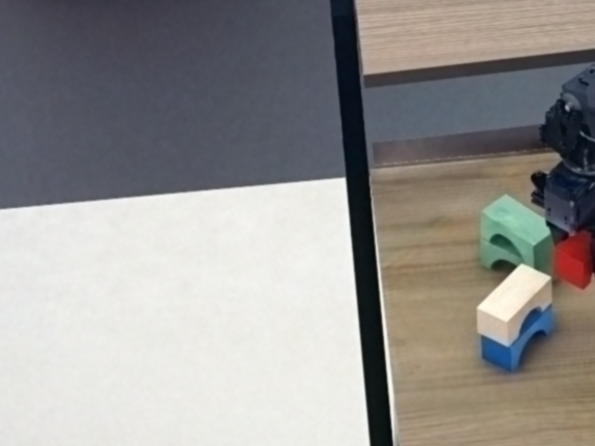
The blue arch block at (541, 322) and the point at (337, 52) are 1.0 ft apart.
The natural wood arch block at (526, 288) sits 10.0 ft from the camera.
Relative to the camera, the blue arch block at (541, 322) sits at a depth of 10.1 ft.
